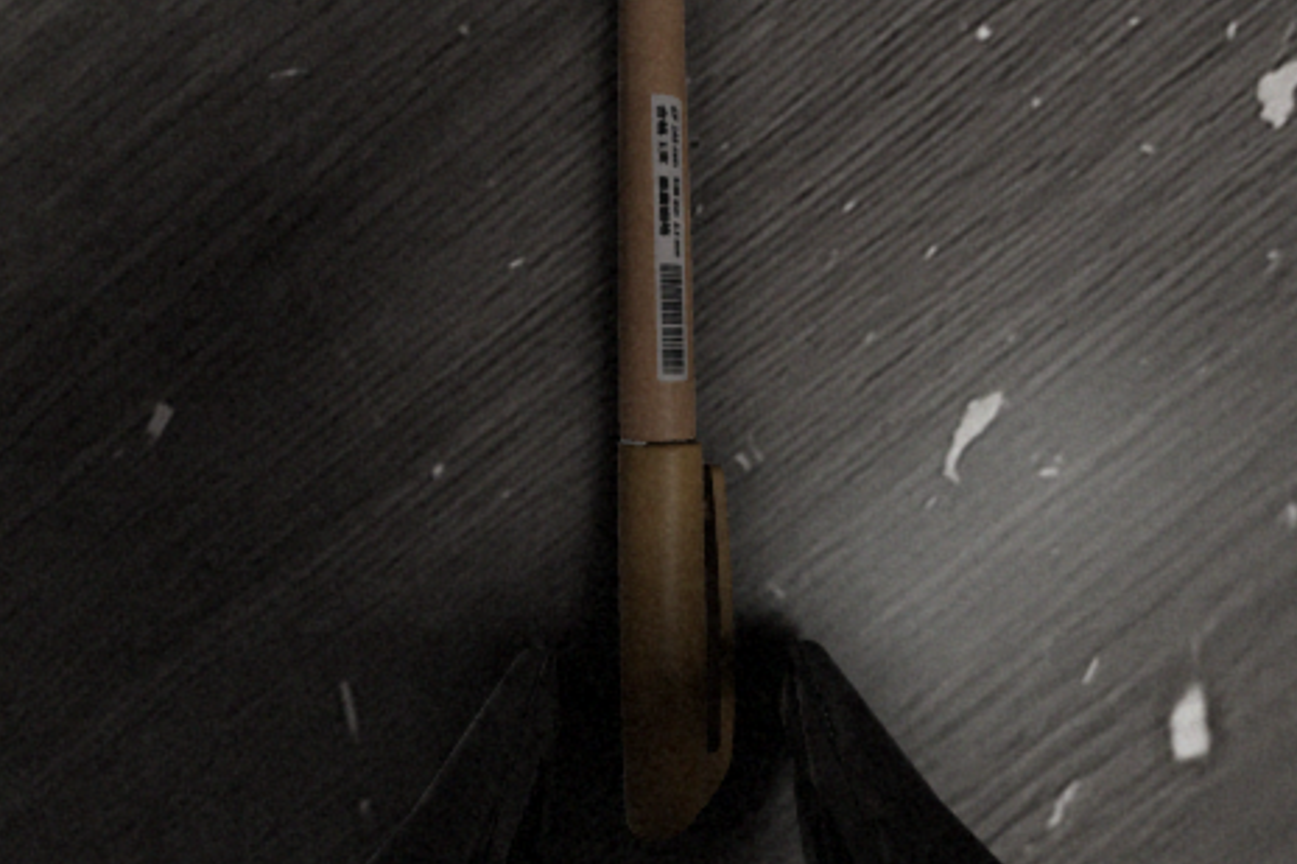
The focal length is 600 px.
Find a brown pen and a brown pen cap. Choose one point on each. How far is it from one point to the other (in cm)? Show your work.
Brown pen: at (661, 93), depth ≈ 8.9 cm
Brown pen cap: at (655, 655), depth ≈ 8.6 cm
Offset in the image plane ≈ 8.2 cm
Depth offset = 8.9 − 8.6 = 0.3 cm
Total distance = √(offset in the image plane² + depth offset²) = √(8.2² + 0.3²) = 8.2 cm
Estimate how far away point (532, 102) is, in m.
0.10
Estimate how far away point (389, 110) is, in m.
0.10
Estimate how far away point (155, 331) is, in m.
0.10
